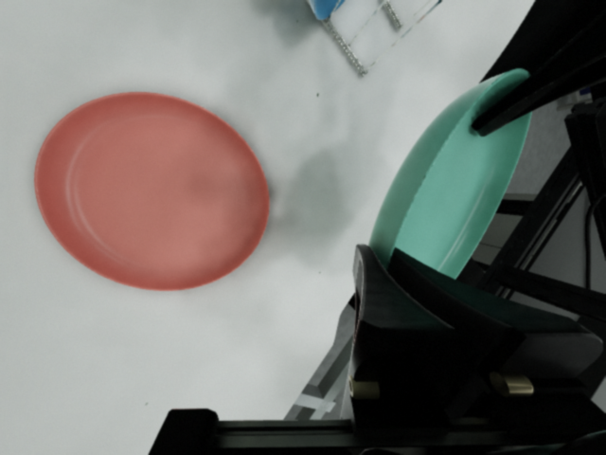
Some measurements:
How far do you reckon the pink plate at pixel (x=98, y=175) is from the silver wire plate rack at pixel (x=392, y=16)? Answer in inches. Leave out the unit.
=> 15.6
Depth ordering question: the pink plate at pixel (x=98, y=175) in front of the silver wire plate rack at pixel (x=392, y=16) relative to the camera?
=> Yep.
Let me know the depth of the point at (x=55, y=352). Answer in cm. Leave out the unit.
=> 20.5
